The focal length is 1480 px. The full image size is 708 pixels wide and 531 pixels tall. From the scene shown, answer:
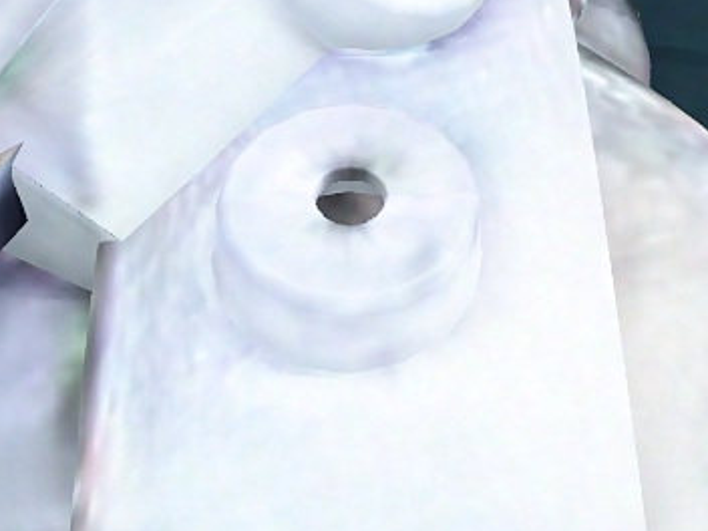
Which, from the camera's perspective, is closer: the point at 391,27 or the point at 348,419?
the point at 348,419

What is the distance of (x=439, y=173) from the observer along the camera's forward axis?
164 millimetres

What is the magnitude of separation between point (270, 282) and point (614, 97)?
0.228 feet

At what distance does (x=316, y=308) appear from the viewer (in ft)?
0.508

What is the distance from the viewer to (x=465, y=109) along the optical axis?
184 millimetres

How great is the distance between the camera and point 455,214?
0.160 metres

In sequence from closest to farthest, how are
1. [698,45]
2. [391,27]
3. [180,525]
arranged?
[180,525]
[391,27]
[698,45]

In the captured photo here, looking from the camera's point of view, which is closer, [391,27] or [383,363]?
[383,363]

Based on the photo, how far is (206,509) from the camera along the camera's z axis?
15.4 centimetres

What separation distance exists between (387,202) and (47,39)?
4.8 centimetres

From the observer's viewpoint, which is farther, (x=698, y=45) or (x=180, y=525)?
(x=698, y=45)

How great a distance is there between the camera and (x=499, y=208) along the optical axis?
0.175 m

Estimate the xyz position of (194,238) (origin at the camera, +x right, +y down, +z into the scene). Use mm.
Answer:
(-18, -3, 173)

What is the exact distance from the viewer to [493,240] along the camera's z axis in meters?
0.172

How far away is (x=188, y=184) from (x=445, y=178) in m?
0.033

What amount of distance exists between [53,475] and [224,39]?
5.8 cm

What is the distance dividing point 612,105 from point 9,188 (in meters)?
0.081

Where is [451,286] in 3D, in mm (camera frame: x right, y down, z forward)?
(10, 2, 159)

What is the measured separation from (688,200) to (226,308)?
0.214 ft

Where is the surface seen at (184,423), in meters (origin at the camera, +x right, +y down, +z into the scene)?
(-0.018, 0.017, 0.159)

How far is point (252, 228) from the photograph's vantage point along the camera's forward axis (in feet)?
0.523

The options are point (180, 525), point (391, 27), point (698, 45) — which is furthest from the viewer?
point (698, 45)

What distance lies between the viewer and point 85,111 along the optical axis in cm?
17.7
